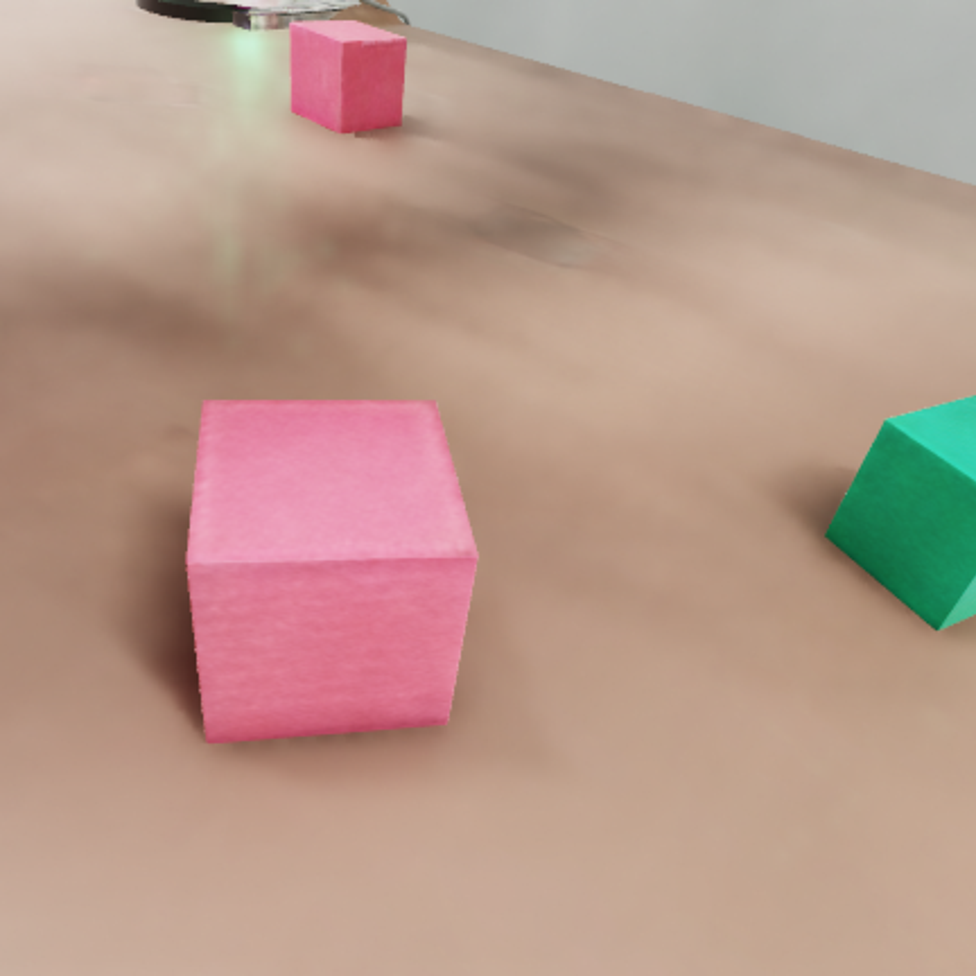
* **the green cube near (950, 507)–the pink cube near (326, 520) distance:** 0.191 m.
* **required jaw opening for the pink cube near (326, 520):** 0.059 m.
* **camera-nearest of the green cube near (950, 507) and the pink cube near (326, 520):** The pink cube.
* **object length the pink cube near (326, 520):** 0.083 m.
